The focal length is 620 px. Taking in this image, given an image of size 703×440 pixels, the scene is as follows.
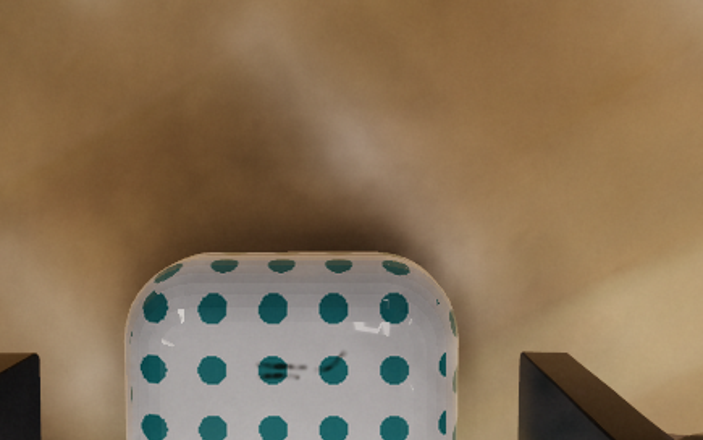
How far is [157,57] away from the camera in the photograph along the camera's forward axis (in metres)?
0.131

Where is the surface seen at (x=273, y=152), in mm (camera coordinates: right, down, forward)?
(-17, -14, 132)

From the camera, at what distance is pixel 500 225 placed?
0.134 meters

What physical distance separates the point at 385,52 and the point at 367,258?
4.6 centimetres

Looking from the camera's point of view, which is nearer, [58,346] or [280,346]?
[280,346]

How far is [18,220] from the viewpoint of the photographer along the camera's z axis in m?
0.133

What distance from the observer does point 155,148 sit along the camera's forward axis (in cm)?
13.2

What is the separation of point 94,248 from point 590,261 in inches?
4.25

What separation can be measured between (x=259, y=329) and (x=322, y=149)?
4.6cm

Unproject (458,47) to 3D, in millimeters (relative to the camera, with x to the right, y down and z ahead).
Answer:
(23, -37, 131)

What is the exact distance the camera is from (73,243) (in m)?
0.133

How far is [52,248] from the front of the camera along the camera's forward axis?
0.133 metres

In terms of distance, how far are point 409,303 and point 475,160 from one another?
0.043 meters

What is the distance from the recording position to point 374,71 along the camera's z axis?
132 millimetres

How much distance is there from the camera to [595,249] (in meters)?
0.135

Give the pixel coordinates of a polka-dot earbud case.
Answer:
(280,408)

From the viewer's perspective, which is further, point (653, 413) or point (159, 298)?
point (653, 413)
